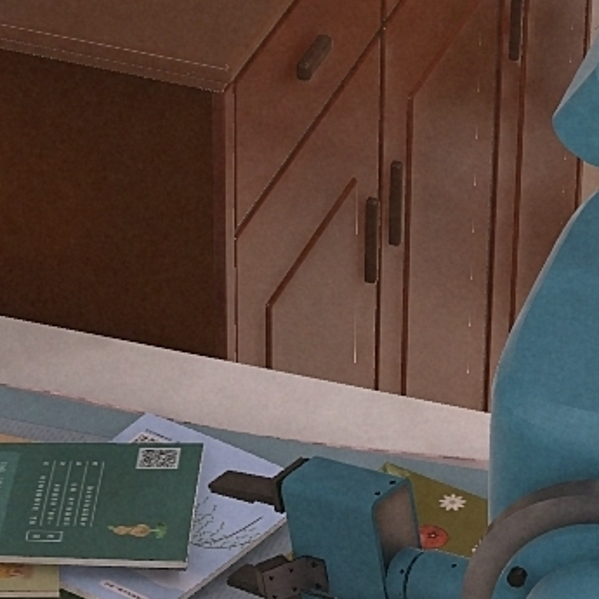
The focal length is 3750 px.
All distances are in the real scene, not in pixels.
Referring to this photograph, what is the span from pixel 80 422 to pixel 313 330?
425 millimetres

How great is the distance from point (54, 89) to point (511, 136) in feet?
3.202

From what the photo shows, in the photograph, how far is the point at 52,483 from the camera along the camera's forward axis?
2.891m

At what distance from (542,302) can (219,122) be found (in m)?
0.982

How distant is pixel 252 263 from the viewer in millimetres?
3192

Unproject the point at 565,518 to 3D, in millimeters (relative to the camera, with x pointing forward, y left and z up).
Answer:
(1987, -141, -116)

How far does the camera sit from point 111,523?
283.8cm

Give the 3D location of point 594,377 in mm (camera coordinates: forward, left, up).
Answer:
(2030, -160, -42)

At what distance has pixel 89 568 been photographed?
281.5cm

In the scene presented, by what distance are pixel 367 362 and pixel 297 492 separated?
0.949m

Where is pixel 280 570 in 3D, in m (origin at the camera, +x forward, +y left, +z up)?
(2.671, 0.014, -0.193)

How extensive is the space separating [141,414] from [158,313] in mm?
162

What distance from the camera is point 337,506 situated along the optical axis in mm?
2633

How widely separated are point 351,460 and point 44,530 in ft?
0.908

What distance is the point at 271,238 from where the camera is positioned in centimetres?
323.1

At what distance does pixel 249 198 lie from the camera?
10.330 ft

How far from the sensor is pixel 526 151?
402.0cm

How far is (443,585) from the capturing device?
2.606 m
